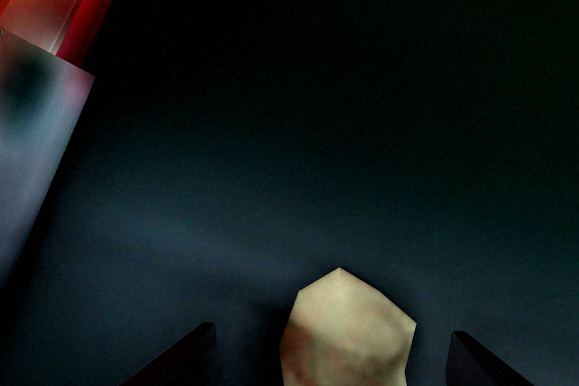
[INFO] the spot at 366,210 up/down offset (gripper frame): 0.9 inches up
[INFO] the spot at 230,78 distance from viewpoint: 5.4 inches
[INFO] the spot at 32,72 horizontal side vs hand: left
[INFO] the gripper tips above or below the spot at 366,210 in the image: below
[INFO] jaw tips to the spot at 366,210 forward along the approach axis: 1.2 inches
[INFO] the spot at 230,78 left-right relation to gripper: left
